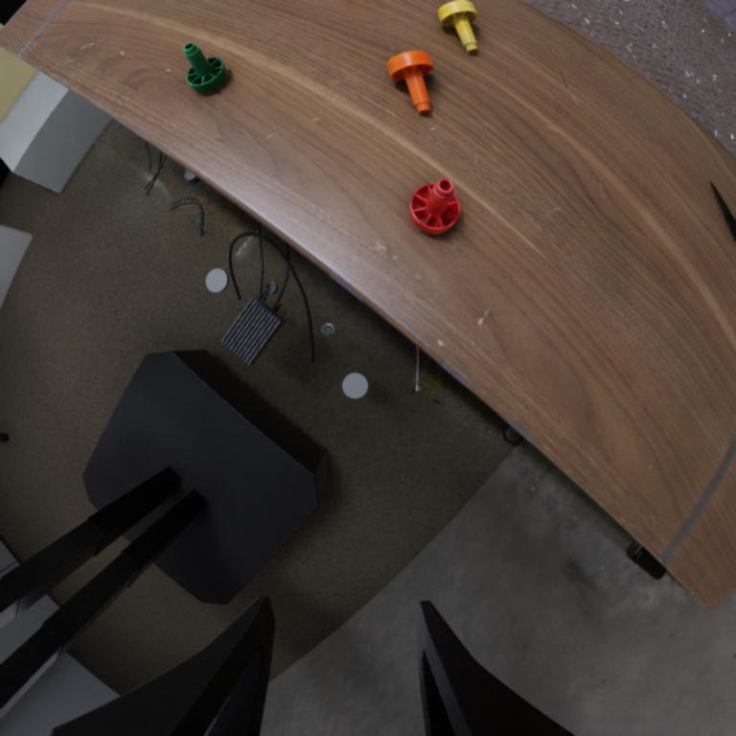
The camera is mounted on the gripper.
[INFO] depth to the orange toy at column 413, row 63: 20.4 centimetres
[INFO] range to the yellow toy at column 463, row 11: 20.2 centimetres
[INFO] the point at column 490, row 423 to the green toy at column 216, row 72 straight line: 112.4 centimetres
